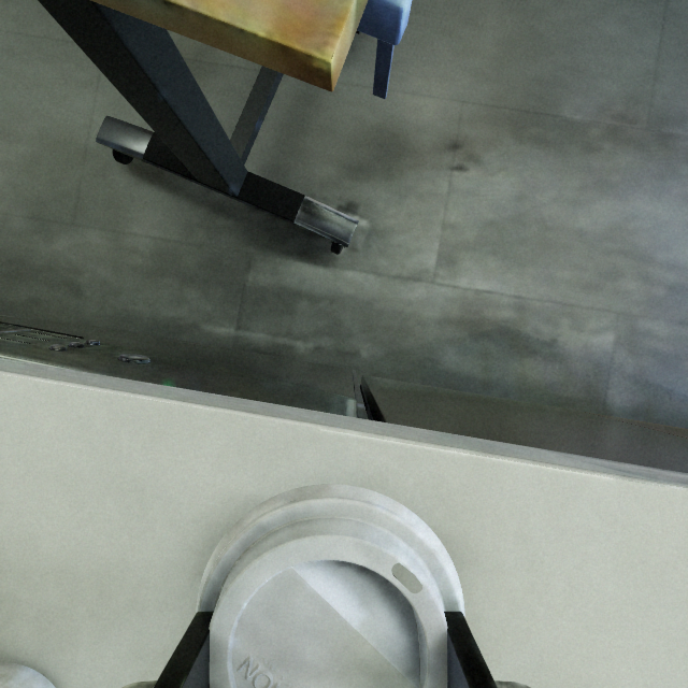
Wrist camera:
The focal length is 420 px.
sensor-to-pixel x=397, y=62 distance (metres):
1.055
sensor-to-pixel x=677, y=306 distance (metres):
1.032
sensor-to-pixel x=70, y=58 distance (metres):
1.069
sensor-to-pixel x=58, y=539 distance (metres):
0.183
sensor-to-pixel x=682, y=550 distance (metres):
0.179
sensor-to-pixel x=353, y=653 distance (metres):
0.129
